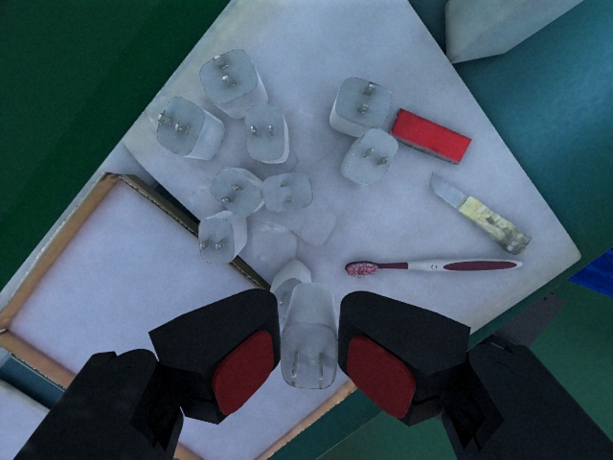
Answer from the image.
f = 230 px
Query: As seen in the photo, which lies farther from the camera: point (309, 363) or point (429, 127)? Answer in JSON.
Result: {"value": "point (429, 127)"}
Query: Any idea how far point (469, 405) is from the white power adapter at (301, 333) (cm)? Answer in JSON.
Result: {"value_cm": 7.3}
Query: Find the depth of the white power adapter at (301, 333). Report lengths in cm. Answer in JSON.
Result: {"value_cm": 11.7}
Query: Which is farther away in this picture, point (469, 405) or point (256, 388)? Answer in JSON.
Result: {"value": "point (256, 388)"}
Query: Which one is less deep in the scene, point (521, 347) or point (89, 199)? Answer in JSON.
Result: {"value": "point (521, 347)"}
Query: Judge whether point (62, 44) lies more than 40 centimeters away from the camera. Answer in JSON.
Result: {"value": false}
